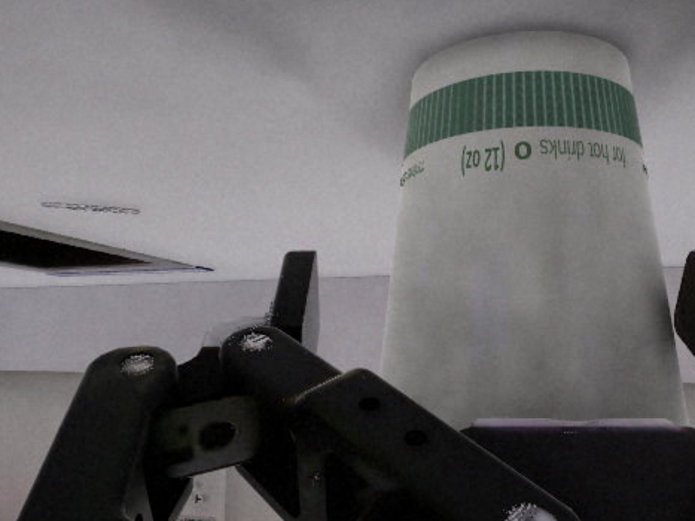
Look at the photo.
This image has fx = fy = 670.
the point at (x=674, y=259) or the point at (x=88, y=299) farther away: the point at (x=88, y=299)
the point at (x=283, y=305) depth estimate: 13 cm
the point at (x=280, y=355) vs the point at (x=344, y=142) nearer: the point at (x=280, y=355)
